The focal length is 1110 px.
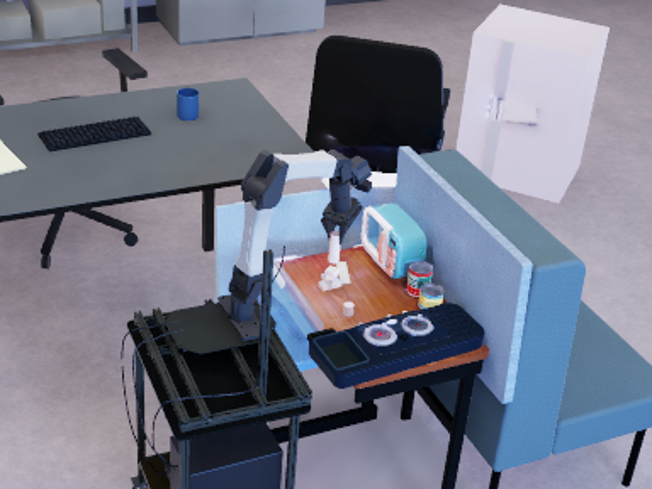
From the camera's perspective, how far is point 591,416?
322.5cm

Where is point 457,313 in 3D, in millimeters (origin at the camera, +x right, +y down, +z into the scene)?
(361, 189, 3060)

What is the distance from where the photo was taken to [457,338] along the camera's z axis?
2960 millimetres

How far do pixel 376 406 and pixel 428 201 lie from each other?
885mm

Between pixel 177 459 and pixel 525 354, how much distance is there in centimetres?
95.6

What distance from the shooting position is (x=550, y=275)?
283.3cm

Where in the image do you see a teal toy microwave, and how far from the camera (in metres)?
[403, 240], 3.174 metres

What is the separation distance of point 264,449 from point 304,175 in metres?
0.72

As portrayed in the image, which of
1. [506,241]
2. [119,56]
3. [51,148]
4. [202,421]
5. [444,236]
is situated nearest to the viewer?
[202,421]

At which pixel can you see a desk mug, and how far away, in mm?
(185,107), 3936 mm

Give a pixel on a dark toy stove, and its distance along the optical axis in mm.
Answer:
(394, 350), 2901 mm

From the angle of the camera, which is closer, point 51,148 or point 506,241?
point 506,241

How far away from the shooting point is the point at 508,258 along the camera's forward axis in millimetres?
2846

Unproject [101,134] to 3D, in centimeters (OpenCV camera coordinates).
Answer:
(-76.5, -37.2, 378.9)

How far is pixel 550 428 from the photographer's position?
124.75 inches

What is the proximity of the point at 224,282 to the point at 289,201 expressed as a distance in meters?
0.32

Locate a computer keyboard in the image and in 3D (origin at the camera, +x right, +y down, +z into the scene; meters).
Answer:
(85, 134), at (-0.818, -0.373, 3.795)

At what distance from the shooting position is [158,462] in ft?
10.76

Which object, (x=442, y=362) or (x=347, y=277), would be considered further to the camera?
(x=347, y=277)

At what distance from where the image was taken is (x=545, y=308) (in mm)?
2889

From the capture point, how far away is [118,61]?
4427mm
